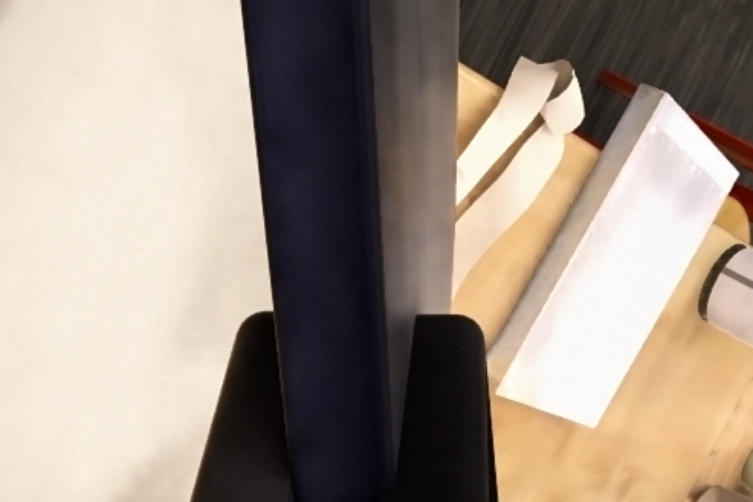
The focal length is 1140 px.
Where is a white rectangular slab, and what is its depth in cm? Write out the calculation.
Position in the image: (640, 191)
Endpoints: (533, 406), (693, 122)
Apparent size = √((693 − 533)² + (406 − 122)²) = 326 px
Physical size ≈ 21.1 cm
Distance = focal length × physical size ÷ apparent size = 1140 × 21.1 ÷ 326 = 73.8 cm
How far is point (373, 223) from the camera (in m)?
0.057
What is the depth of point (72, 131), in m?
0.380
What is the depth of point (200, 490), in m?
0.068
